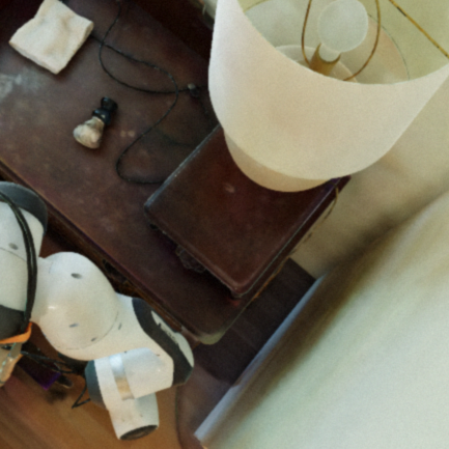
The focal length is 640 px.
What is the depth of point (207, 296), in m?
1.244
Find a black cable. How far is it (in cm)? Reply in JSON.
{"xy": [195, 91], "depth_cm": 134.3}
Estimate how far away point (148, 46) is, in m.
1.381
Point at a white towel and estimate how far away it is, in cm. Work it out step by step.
Position in the image: (50, 41)
Opposite edges: (32, 19), (75, 52)
Size in the image = √((75 − 32)² + (52 − 19)²) = 54 px
Actual size ≈ 11.0 cm
Depth = focal length × actual size / size in the image = 640 × 11.0 / 54 = 130.4 cm
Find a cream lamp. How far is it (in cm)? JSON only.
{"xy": [437, 8], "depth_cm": 81.4}
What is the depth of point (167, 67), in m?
1.372
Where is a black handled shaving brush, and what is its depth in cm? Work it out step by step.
Position in the image: (86, 135)
Opposite edges: (83, 144), (106, 97)
Size in the image = √((106 − 83)² + (144 − 97)²) = 52 px
Actual size ≈ 10.7 cm
Depth = focal length × actual size / size in the image = 640 × 10.7 / 52 = 131.7 cm
